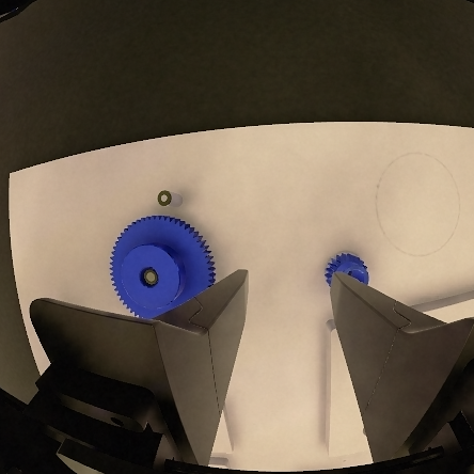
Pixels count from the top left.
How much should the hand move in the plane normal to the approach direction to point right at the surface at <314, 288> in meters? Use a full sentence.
The planar move that aligns the end effector with the surface at <314, 288> is 0.016 metres right and 0.022 metres down.
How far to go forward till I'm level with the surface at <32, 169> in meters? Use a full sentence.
Along the tool axis, the surface at <32, 169> sits beyond the tool tip by 0.050 metres.
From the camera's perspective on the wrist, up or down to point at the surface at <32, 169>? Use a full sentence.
In the camera picture, the vertical way to aim at the surface at <32, 169> is up.
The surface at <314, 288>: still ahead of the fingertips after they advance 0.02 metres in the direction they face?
Yes.
